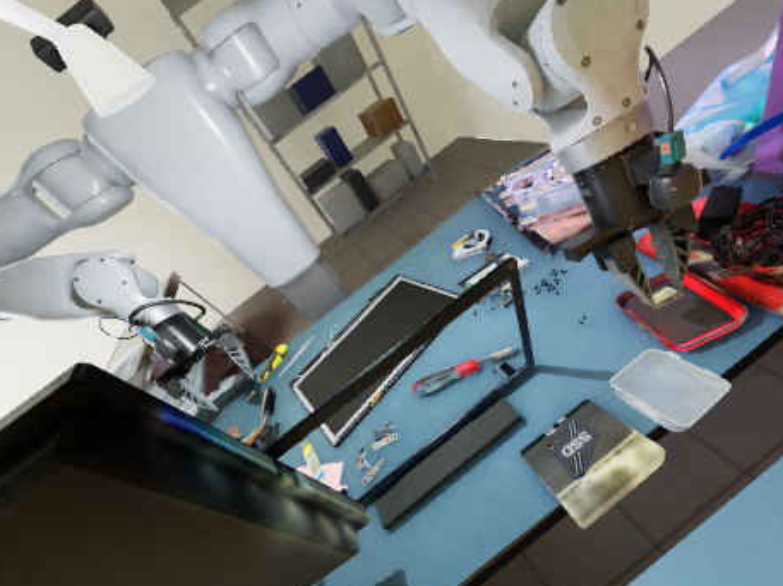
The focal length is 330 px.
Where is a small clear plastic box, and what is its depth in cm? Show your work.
Position in the image: (691, 393)
Edge pixels: (649, 418), (683, 361)
Size in pixels = √((683 - 649)² + (418 - 361)²) = 66 px
Actual size ≈ 6.7 cm
Distance from the camera = focal length × actual size / size in pixels = 330 × 6.7 / 66 = 33.5 cm
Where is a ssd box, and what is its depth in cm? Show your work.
Position in the image: (600, 477)
Edge pixels: (551, 491), (628, 426)
Size in pixels = √((628 - 551)² + (491 - 426)²) = 101 px
Actual size ≈ 9.7 cm
Distance from the camera = focal length × actual size / size in pixels = 330 × 9.7 / 101 = 31.7 cm
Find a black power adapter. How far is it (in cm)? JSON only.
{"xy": [720, 201], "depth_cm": 39.4}
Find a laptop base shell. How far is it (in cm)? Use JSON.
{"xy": [549, 237], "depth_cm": 57.3}
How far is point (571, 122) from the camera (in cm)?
33.0
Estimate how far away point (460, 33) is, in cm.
31.3
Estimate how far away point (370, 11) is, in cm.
43.9
